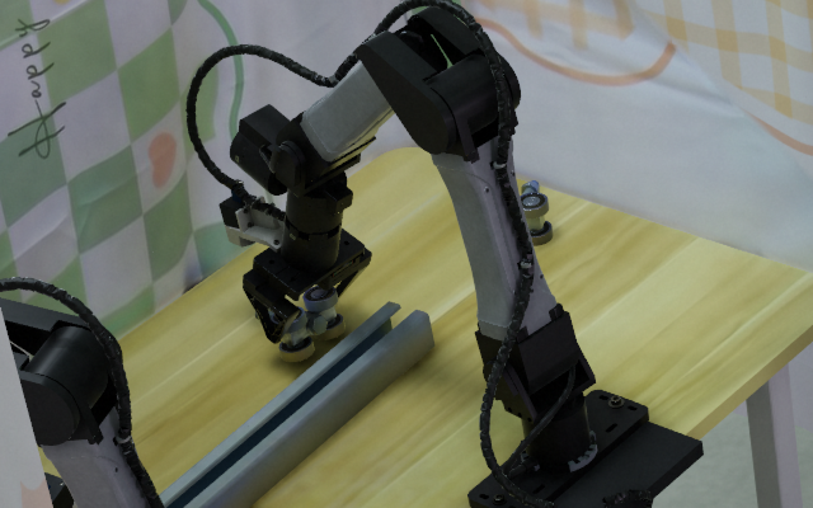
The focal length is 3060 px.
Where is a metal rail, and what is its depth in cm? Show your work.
Position in the image: (379, 363)
Edges: (280, 392), (323, 443)
Apparent size = sqrt((323 - 280)^2 + (443 - 392)^2) = 67 px
Real size: about 6.6 cm
Depth = focal length * real size / apparent size = 3060 * 6.6 / 67 = 301.4 cm
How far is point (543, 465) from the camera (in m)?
2.858
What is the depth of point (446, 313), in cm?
314.4
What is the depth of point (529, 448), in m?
2.861
